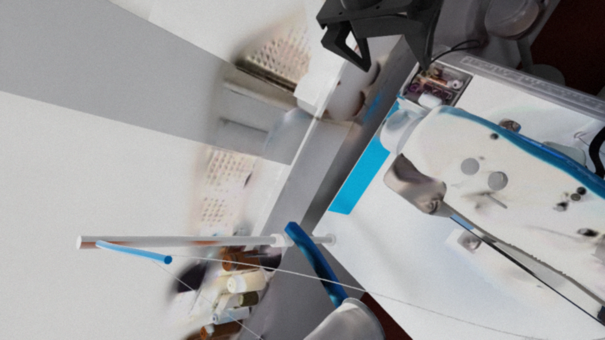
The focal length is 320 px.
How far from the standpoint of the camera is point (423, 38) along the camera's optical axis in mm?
289

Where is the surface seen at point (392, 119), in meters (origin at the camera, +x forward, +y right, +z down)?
(0.512, 0.144, -0.081)

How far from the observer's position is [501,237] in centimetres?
38.8

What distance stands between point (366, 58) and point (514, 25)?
613 mm

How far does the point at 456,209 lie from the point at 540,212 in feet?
0.302

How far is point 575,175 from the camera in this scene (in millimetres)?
350

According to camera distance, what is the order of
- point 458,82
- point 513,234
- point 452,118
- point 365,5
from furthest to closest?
point 458,82
point 452,118
point 513,234
point 365,5

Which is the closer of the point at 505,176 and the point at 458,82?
the point at 505,176

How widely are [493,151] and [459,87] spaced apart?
312 millimetres

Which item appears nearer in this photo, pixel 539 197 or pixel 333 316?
pixel 539 197

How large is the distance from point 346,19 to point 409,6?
0.063 meters

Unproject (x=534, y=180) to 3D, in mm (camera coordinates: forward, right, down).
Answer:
(368, 268, 13)

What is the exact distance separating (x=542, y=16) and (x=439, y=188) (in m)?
0.649

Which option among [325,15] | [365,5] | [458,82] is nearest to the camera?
[365,5]

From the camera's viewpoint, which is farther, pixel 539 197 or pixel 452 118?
pixel 452 118

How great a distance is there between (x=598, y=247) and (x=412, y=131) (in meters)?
0.253

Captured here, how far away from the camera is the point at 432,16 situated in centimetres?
28.7

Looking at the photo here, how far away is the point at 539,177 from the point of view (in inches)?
14.39

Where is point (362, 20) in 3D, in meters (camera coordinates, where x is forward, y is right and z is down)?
(0.302, 0.057, -0.142)

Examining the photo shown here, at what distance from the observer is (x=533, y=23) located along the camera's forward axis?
76.8cm

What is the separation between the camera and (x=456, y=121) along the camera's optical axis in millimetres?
439

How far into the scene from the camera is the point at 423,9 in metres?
0.290

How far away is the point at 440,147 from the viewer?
0.441 m
